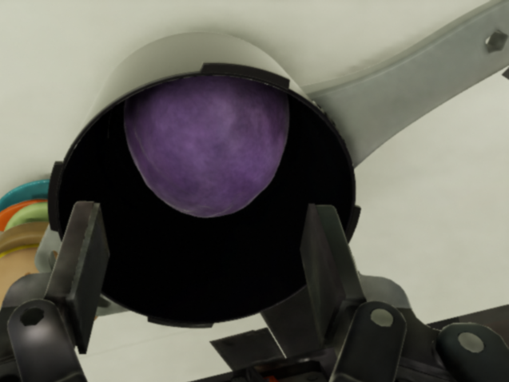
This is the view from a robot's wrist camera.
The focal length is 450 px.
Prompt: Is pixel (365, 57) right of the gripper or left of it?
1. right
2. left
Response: 1. right

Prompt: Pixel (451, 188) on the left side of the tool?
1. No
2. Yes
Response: 1. No

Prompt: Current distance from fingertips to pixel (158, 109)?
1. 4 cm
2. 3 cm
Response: 1. 4 cm

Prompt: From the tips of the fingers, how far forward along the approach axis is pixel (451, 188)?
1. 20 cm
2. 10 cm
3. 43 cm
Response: 2. 10 cm

